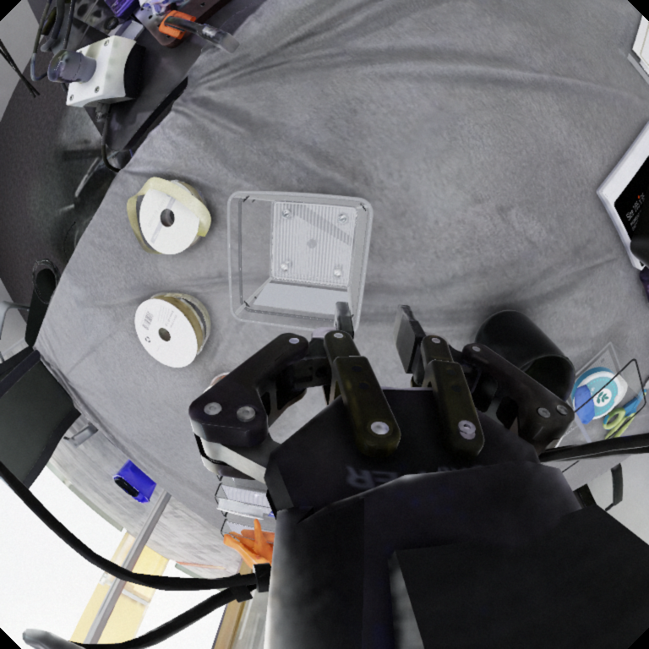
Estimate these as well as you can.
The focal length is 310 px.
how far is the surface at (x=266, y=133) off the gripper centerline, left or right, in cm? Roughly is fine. Left by 9 centimeters.
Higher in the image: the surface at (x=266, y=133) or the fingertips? The surface at (x=266, y=133).
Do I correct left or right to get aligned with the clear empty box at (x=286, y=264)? Left.
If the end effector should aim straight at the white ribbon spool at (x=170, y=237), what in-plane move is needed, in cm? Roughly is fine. Left by 20 centimeters; up by 3 centimeters.
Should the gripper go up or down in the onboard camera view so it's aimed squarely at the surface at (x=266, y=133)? Up.
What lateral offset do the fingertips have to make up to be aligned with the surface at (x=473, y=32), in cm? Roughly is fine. Right by 12 centimeters.
